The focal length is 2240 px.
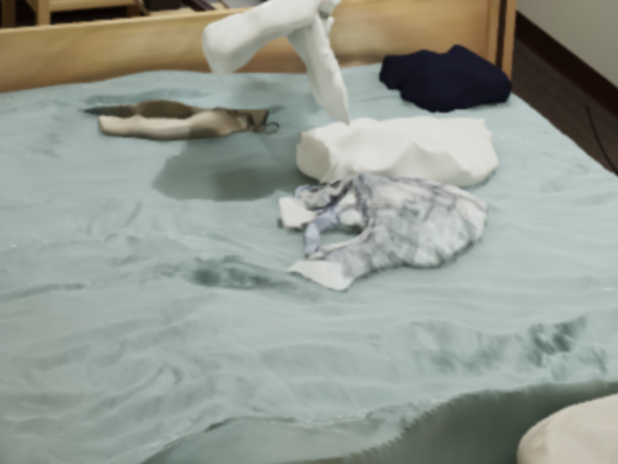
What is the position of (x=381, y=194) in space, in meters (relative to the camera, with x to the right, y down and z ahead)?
(0.140, -0.072, 4.319)

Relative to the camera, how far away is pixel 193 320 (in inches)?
155.67

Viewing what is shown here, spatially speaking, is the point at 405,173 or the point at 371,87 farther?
the point at 371,87

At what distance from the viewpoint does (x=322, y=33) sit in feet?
14.203

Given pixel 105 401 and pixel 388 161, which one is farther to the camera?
pixel 388 161

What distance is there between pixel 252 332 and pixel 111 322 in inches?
9.75

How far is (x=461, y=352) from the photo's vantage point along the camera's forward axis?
389.2 centimetres

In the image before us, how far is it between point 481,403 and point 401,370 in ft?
1.184

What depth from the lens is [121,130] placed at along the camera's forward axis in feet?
15.283

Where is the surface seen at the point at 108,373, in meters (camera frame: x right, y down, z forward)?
(-0.339, 0.240, 3.808)

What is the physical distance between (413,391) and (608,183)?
96.0 cm

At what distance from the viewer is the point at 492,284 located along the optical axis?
4.146 meters

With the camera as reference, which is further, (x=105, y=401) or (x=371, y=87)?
(x=371, y=87)

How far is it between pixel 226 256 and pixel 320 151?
46.3 centimetres

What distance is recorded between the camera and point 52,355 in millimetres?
3846

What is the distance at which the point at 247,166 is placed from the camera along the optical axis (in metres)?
4.597

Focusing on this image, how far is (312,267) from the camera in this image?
162.79 inches
